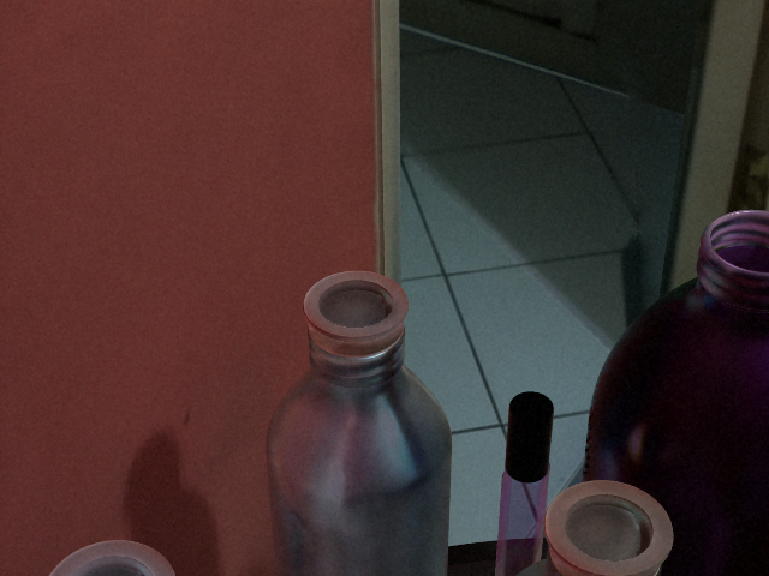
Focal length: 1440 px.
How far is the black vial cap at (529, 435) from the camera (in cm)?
61.7
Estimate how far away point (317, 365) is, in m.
0.486
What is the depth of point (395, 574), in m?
0.519
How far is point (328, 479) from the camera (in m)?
0.491
